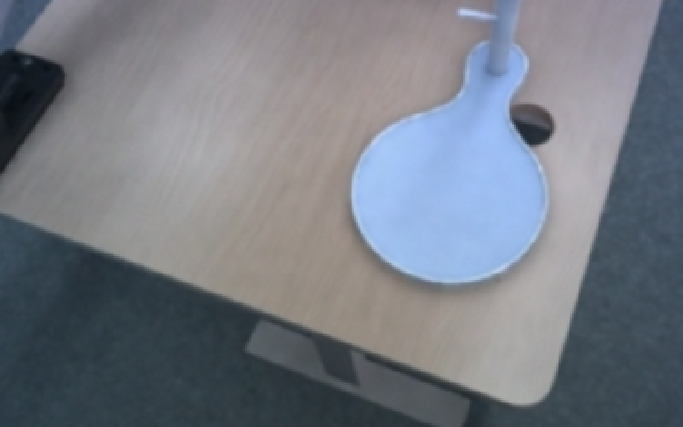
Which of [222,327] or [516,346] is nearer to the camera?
[516,346]

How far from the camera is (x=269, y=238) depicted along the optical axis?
0.63 metres

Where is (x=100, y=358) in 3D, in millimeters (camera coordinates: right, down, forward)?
(-405, 245, 1242)

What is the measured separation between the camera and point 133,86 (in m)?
0.72

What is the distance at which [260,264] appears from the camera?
2.044 feet

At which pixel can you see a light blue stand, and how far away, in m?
[478, 188], 0.626 m

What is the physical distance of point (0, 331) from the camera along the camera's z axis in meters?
1.28

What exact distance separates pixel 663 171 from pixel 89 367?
1074mm

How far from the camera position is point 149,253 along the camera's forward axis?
63.7 centimetres

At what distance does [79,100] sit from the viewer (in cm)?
72.0

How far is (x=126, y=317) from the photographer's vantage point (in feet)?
4.17

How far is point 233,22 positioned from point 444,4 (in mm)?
217

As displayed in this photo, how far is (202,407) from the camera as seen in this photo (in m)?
1.19

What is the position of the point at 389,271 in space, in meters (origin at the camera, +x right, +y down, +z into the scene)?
(0.041, 0.049, 0.609)

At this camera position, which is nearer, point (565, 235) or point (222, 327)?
point (565, 235)

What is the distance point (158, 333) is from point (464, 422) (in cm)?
53.4

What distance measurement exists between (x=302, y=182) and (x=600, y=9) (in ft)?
1.15

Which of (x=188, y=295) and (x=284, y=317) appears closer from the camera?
(x=284, y=317)
